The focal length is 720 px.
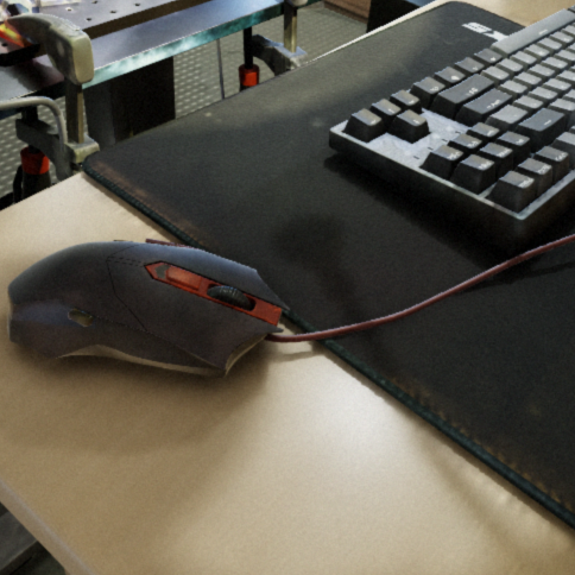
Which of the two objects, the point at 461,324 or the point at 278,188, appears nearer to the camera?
the point at 461,324

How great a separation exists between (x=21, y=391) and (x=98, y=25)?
387mm

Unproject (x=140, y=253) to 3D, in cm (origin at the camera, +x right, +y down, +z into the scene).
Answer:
(-6.3, -1.5, 31.2)

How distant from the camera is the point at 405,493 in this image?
0.278 m

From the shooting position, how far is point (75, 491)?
0.271 meters

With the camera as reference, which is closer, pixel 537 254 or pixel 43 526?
pixel 43 526

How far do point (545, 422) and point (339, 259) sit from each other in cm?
12.8

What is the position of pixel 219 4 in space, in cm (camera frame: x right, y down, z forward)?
(-6.3, -26.5, 66.1)

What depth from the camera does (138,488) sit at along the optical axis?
27.3 centimetres

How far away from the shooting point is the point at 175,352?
29.4 centimetres

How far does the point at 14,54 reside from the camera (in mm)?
545

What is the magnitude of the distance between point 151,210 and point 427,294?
0.499ft

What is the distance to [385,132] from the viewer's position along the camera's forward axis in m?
0.439

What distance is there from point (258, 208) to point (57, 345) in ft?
0.461

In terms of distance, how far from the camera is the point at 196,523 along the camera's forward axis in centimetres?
26.5

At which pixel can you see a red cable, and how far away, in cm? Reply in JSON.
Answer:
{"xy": [474, 282], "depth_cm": 35.7}

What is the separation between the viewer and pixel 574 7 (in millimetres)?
574

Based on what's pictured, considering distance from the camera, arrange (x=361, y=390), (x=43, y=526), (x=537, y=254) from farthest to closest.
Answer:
(x=537, y=254), (x=361, y=390), (x=43, y=526)
